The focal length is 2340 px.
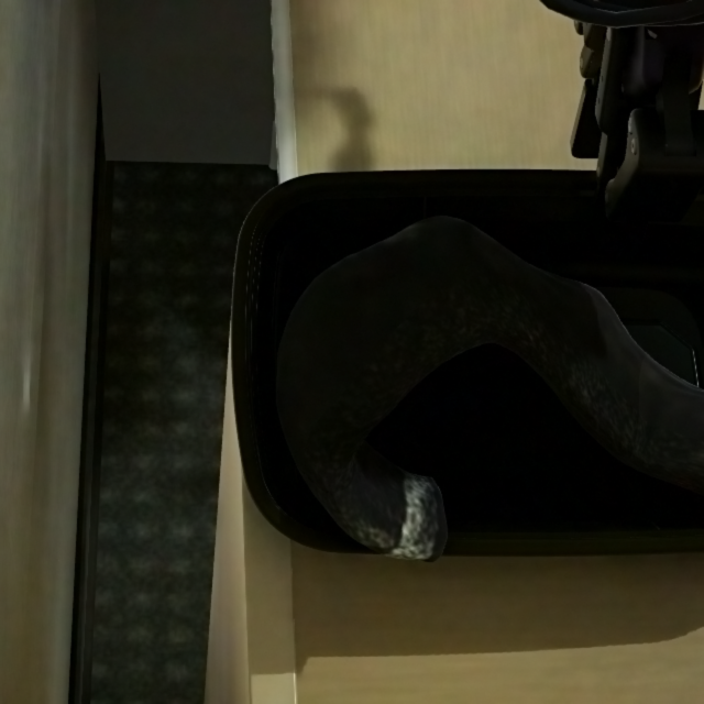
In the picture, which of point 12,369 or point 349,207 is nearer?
point 349,207

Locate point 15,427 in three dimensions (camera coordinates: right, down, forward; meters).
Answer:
(-0.141, 0.032, 0.983)

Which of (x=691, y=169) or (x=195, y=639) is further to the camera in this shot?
(x=195, y=639)

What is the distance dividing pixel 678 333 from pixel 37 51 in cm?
32.9

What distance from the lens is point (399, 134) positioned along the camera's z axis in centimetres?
97.8

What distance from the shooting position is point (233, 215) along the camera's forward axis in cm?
174.4

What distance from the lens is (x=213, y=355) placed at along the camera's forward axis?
169.8cm

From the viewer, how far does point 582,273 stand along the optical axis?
913 millimetres

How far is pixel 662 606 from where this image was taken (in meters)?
0.865

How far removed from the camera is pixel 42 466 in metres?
1.161

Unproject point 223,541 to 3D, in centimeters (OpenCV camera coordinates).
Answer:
(-5.9, 8.7, 107.2)

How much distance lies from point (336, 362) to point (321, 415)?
0.019 m

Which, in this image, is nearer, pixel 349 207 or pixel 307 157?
pixel 349 207

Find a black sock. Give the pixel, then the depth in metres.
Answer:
(589, 354), 0.829 metres

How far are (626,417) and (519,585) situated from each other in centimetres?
8.1

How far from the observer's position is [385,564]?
0.863 m

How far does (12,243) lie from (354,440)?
19.8 cm

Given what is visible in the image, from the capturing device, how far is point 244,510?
86.2cm
